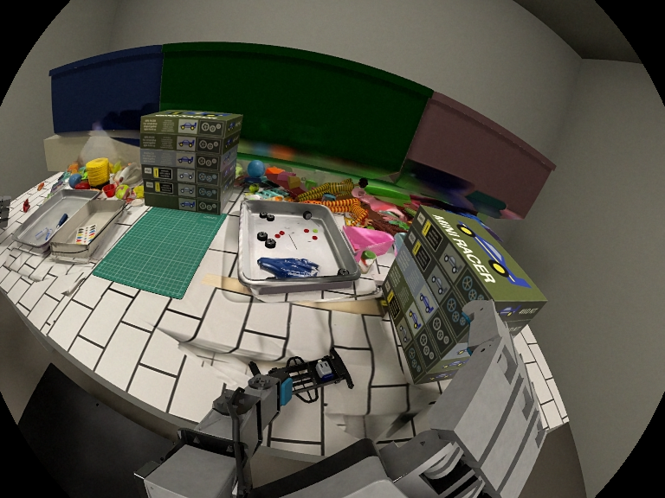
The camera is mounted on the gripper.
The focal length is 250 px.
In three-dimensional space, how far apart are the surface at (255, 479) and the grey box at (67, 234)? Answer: 997 millimeters
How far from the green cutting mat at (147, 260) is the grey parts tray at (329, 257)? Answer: 395 millimeters
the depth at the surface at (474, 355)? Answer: 110 millimeters
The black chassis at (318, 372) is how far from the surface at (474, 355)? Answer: 263 millimeters
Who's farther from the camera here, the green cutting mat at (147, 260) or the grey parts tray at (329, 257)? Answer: the grey parts tray
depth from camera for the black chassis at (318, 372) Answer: 324 millimeters
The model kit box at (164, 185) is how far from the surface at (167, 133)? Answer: 136 millimeters
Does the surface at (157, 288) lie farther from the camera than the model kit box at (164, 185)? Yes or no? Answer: no
